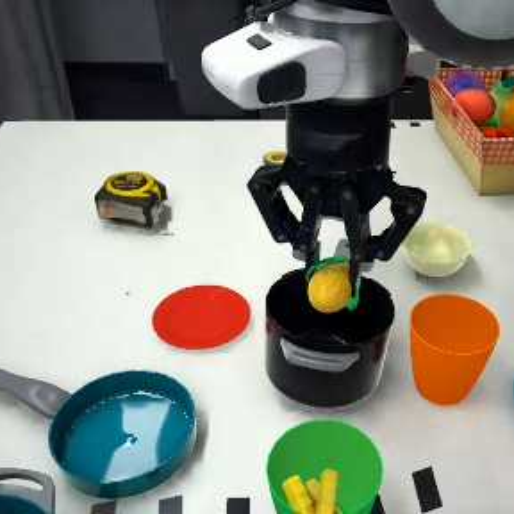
**How far off is the small teal frying pan from whoever took this picture?**
524 mm.

**Any idea how wide the orange cup at (443,372) is?**
69 mm.

**Depth estimate for the toy corn at (332,288), please.**
491 mm.

**Roughly how long would you say the orange cup at (443,372) is?**
99 mm.

**Depth reading at the orange cup at (443,372)?**
533 mm.

